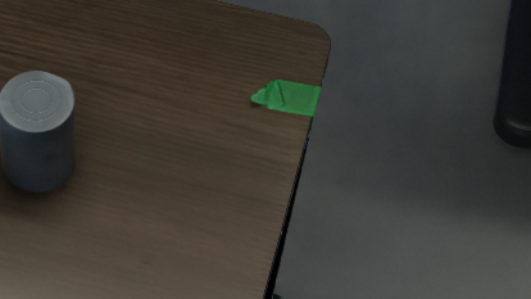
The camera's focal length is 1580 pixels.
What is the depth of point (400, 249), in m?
1.73
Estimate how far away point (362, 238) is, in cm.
173.6
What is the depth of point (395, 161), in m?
1.80
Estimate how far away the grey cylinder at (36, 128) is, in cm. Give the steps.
Actual span ≈ 7.3 cm
Endpoints: (36, 70), (36, 192)
Span in the image = 192 - 70 = 122 px
Depth = focal length * actual span / span in the image = 1580 * 7.3 / 122 = 94.5 cm
